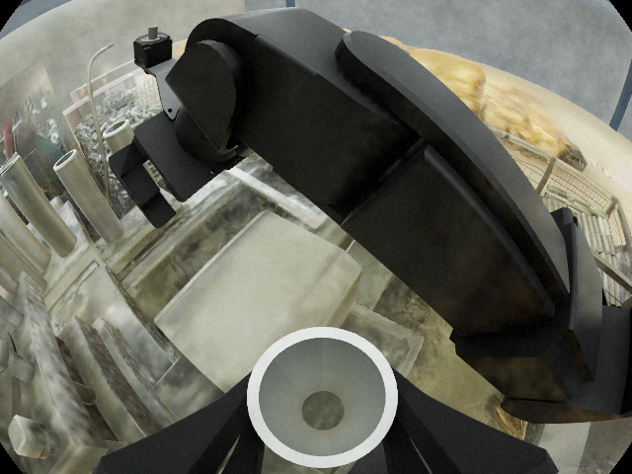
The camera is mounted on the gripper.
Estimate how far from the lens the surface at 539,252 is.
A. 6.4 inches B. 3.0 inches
B
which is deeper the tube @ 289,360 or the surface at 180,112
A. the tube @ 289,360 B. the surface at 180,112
B
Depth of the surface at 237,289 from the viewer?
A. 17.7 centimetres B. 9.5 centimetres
A
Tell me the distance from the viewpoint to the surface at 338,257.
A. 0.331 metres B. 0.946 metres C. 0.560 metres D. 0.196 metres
D
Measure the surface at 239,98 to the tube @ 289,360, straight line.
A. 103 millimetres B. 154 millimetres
A
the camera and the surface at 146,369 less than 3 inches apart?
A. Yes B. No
B
